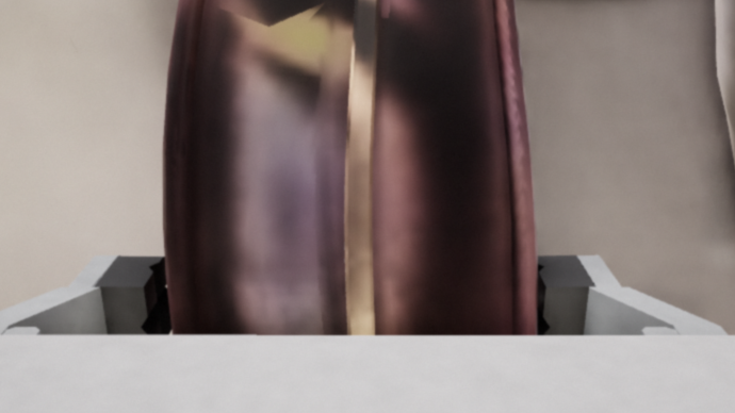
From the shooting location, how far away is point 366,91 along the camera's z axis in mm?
138

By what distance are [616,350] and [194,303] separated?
74mm

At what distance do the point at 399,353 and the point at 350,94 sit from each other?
0.057m

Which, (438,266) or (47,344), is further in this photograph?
(438,266)

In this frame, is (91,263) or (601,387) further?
(91,263)

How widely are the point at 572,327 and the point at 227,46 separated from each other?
0.086 metres

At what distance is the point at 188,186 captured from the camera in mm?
134

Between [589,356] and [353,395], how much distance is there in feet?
0.108

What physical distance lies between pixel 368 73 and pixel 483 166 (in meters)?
0.028

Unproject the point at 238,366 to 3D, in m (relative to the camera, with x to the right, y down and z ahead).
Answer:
(-0.017, 0.021, 0.097)

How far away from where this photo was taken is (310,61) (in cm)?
14.0

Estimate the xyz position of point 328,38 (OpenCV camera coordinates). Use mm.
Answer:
(-8, -33, 144)

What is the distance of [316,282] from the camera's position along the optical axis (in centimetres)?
13.2

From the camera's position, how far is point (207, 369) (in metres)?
0.096

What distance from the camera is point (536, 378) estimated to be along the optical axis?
94mm

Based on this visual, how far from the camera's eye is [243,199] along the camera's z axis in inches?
5.28

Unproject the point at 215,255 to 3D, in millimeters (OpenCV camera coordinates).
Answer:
(-28, 9, 133)

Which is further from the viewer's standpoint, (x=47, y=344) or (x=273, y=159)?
(x=273, y=159)

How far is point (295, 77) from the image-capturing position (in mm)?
139

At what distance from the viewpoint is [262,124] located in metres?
0.136

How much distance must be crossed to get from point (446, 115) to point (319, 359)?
6.0 centimetres
